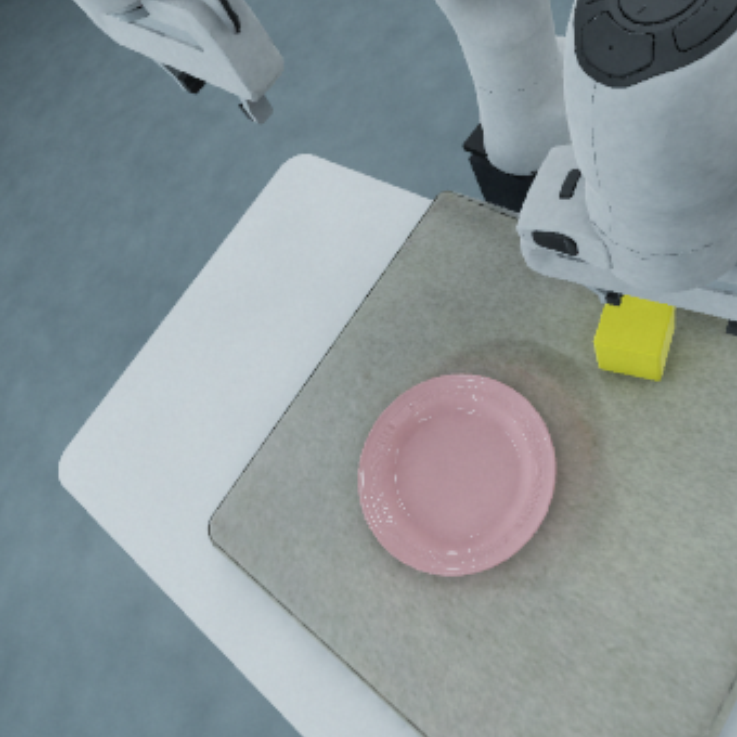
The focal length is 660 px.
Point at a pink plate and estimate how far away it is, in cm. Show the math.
Location: (475, 480)
Edges: (456, 375), (456, 576)
Span in pixels = 576 − 375 = 201 px
Actual span ≈ 19.8 cm
Distance = focal length × actual span ÷ span in pixels = 660 × 19.8 ÷ 201 = 65.0 cm
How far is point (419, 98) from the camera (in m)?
2.008
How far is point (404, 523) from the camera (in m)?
0.654
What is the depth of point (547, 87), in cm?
82.2
